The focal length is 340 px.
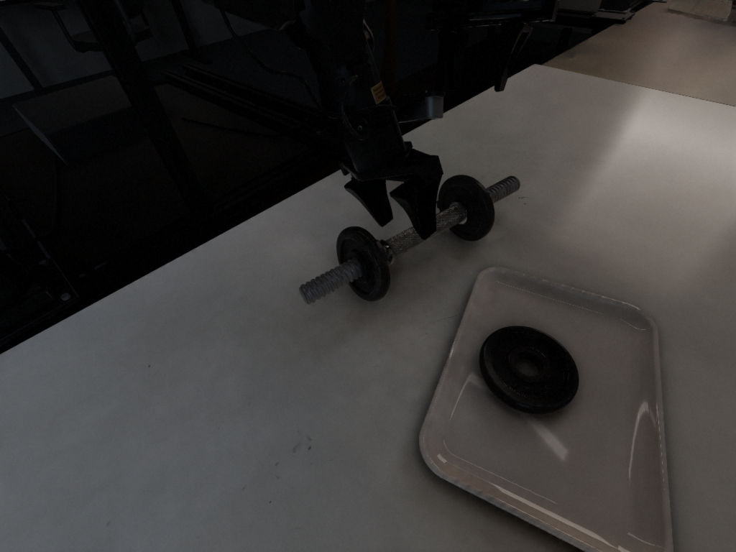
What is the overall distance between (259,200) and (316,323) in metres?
0.352

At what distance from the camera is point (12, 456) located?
32.4 cm

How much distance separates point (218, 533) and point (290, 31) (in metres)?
0.439

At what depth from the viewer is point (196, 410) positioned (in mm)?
345

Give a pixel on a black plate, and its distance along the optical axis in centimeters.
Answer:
[376,278], 37.3 centimeters

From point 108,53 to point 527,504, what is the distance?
2.135 feet

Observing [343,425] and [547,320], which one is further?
[547,320]

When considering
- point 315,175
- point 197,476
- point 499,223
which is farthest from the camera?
point 315,175

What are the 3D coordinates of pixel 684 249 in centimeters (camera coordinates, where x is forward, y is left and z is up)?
(46.3, -43.3, 3.7)

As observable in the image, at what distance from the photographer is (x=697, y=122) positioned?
2.281 feet

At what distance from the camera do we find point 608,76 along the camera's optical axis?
0.878m

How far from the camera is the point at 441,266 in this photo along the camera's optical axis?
462mm

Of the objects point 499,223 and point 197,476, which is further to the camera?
point 499,223

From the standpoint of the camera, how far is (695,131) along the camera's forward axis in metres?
0.670

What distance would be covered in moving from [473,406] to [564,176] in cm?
46.3

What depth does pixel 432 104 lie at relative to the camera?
36.1cm

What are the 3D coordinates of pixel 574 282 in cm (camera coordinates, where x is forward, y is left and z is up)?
(43.3, -26.4, -0.8)

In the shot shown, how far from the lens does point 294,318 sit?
1.363 feet
